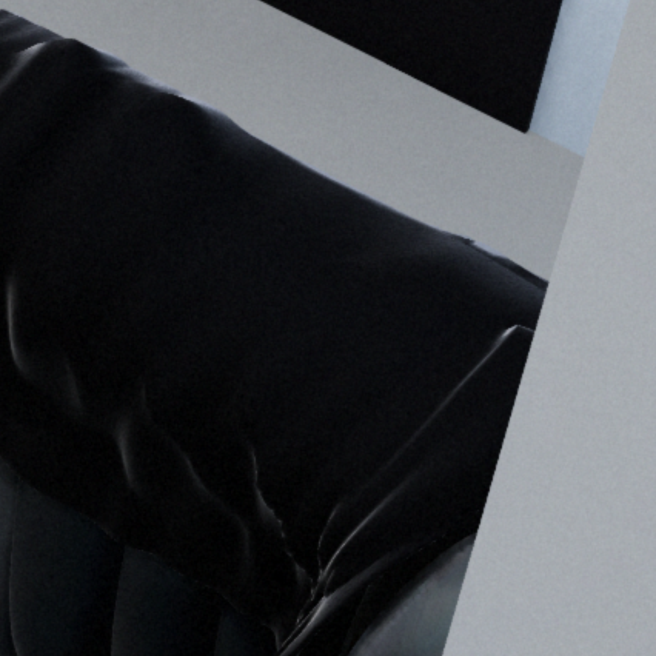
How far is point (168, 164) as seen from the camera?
1724mm

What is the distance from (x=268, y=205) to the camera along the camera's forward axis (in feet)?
5.709

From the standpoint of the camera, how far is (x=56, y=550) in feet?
6.257

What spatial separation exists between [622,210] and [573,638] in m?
0.215

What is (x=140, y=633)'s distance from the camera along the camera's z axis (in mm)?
1906

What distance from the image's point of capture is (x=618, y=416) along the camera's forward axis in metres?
0.842

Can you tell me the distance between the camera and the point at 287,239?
1.711m

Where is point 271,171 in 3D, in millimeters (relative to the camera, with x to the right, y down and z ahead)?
(-42, -116, 1773)

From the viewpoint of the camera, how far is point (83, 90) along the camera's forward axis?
69.06 inches

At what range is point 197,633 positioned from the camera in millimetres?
1874

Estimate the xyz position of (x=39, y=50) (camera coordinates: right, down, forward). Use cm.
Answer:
(-21.2, -20.5, 176.8)

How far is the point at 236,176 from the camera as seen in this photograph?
5.735 ft

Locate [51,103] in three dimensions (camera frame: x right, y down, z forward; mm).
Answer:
(-200, -162, 1739)

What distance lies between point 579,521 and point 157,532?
3.132 feet
